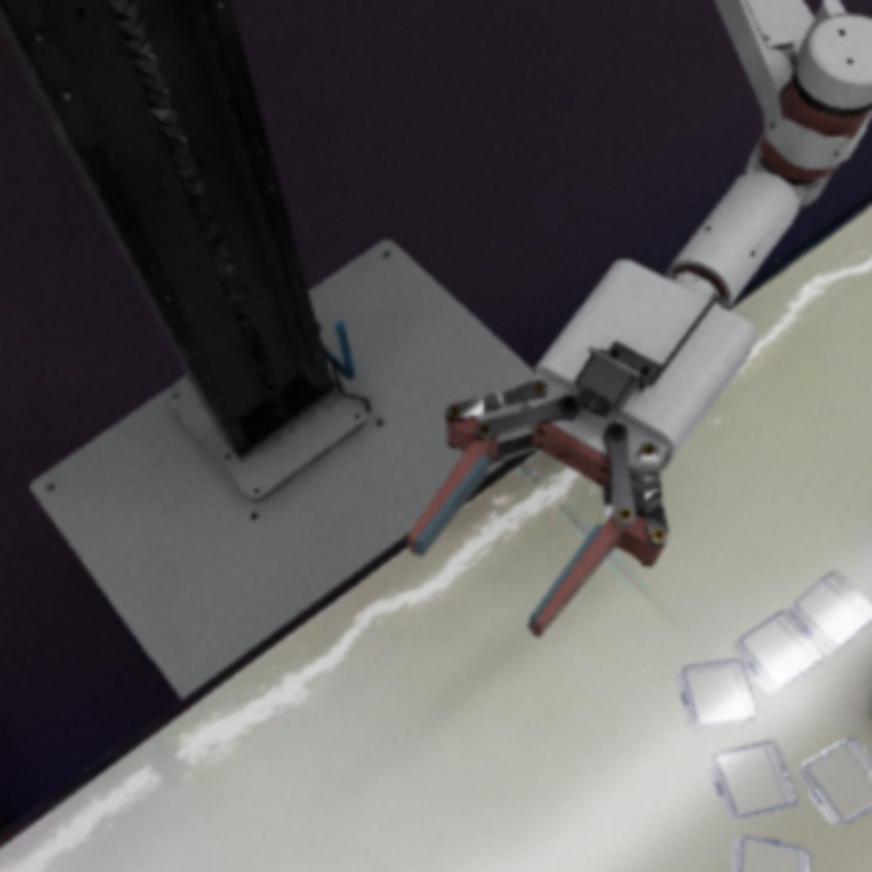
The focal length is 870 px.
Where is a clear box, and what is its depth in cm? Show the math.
Pixel: (829, 624)
Opposite edges: (807, 634), (857, 590)
Size in pixels = √((857 - 807)² + (634 - 590)²) = 67 px
Physical size ≈ 4.1 cm
Depth = focal length · physical size / size in pixels = 870 · 4.1 / 67 = 53.2 cm
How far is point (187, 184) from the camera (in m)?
0.67
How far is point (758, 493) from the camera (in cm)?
57.8
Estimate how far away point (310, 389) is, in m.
1.00
